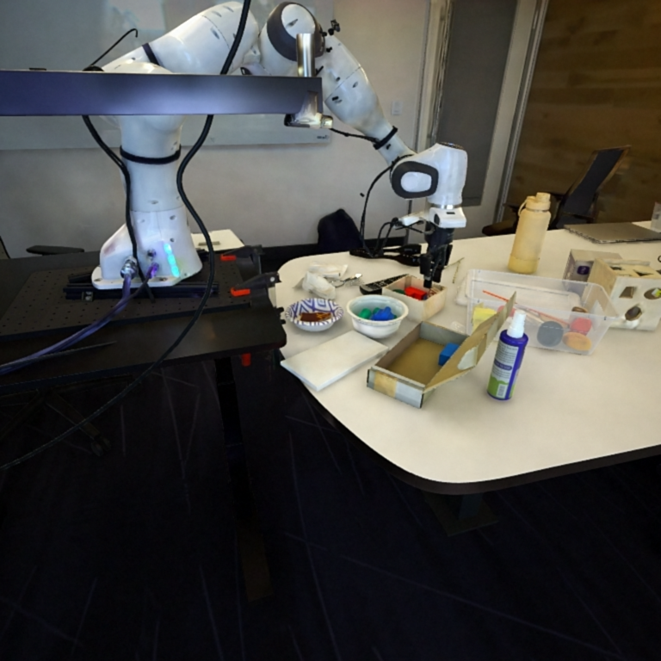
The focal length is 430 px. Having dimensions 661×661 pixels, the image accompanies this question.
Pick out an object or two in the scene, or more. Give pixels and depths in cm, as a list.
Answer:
- white bowl [396,305]: 110.8 cm
- white rectangular slab [357,352]: 98.3 cm
- brown cardboard package [412,373]: 92.5 cm
- laptop [602,233]: 181.2 cm
- yellow water bottle [522,261]: 142.7 cm

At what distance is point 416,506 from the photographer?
151.5cm

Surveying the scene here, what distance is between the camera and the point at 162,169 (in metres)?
0.80

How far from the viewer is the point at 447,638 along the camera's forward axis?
45.39 inches

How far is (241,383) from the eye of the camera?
212.8 centimetres

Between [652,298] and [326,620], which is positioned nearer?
[652,298]

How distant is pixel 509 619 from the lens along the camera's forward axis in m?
1.20

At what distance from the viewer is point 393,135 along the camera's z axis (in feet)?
3.51

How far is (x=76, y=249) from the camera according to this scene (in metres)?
1.75

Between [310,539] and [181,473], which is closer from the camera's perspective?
[310,539]

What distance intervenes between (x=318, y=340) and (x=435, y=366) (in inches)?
11.20

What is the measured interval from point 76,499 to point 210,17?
155.0 cm

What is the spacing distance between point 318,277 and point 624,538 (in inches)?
52.46

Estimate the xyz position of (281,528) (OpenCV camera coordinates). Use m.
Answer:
(-0.167, 0.665, 1.433)

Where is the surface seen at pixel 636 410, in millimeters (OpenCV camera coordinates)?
(600, 156, 835)

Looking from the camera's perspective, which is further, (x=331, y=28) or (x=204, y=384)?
(x=204, y=384)

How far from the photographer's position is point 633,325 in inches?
43.92

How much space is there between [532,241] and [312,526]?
1.20m
